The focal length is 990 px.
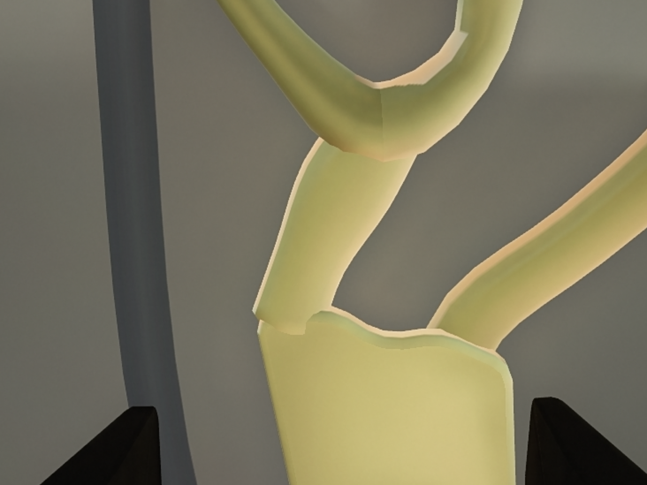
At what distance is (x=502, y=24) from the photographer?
0.317 feet

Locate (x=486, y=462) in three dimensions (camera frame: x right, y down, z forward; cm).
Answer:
(1.8, 2.4, 10.8)

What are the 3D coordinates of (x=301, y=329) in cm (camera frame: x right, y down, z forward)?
(-0.2, 0.9, 10.5)

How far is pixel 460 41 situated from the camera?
9.8 centimetres

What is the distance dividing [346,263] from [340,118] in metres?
0.016

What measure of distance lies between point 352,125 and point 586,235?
0.027 m

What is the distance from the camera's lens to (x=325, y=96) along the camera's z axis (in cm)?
9.8

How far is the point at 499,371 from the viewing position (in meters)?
0.105

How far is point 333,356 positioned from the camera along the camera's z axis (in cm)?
10.5

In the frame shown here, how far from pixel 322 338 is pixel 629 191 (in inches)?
1.40

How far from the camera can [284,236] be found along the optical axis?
10.4cm

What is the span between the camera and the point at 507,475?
108mm

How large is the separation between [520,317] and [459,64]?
0.028m

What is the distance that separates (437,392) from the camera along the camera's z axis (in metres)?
0.106

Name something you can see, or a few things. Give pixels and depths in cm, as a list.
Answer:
- yellow handled scissors (364,395): 10.6 cm
